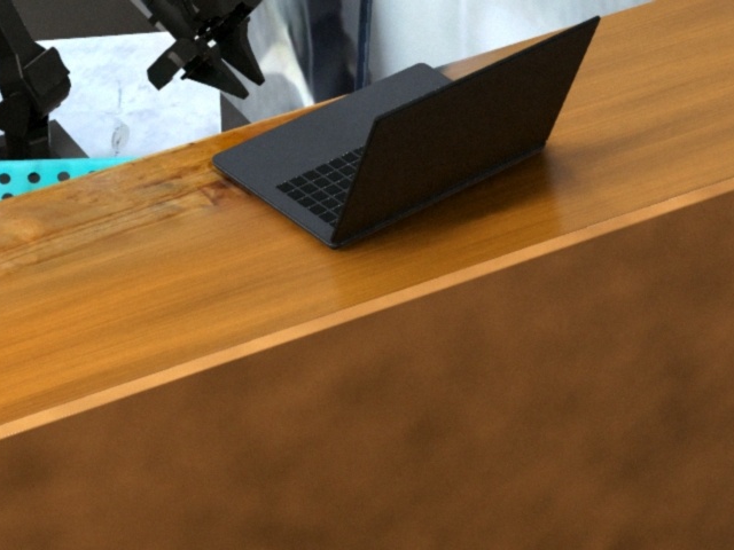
> Ranking the dark open laptop computer seen at (483, 132) and the thin dark pole seen at (360, 81) by distance from the camera, which comes out farther? Answer in JSON.
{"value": "thin dark pole"}
> Ranking the spot at pixel (682, 518) and the spot at pixel (219, 120) by distance from the camera, which comes out farther? Answer in JSON.
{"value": "spot at pixel (219, 120)"}
> How far is the spot at pixel (610, 226) from where the picture was taken (feet)? Answer in JSON.
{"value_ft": 11.1}
